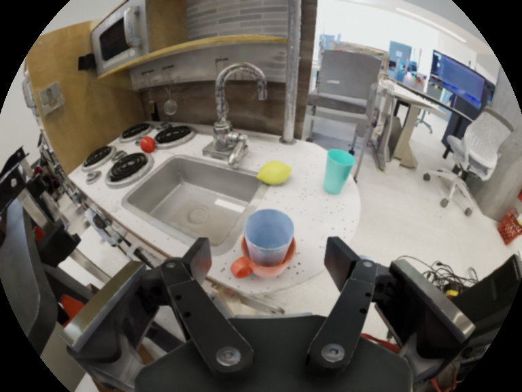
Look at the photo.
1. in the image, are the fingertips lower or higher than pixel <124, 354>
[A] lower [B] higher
[B] higher
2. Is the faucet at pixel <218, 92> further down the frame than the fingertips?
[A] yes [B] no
[B] no
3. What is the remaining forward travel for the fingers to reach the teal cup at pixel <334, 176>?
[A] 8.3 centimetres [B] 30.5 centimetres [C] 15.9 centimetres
[C] 15.9 centimetres
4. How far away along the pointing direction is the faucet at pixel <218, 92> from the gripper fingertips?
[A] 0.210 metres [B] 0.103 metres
[A] 0.210 metres
